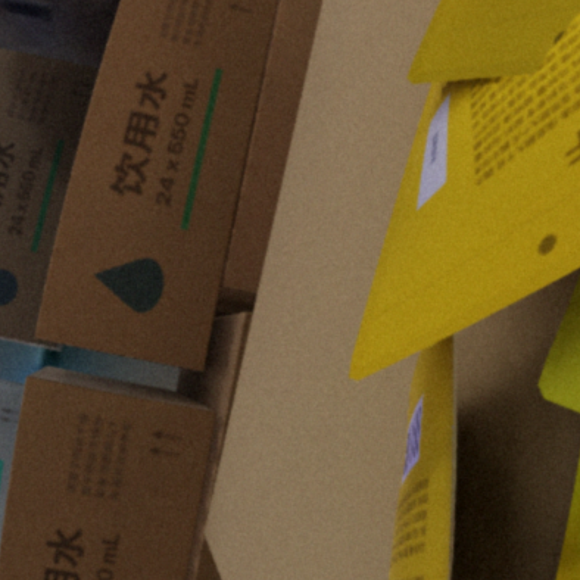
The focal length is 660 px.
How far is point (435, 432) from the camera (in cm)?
20.0
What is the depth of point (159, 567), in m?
0.79
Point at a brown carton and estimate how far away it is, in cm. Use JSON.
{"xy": [168, 177], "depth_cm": 81.5}
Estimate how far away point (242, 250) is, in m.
0.84
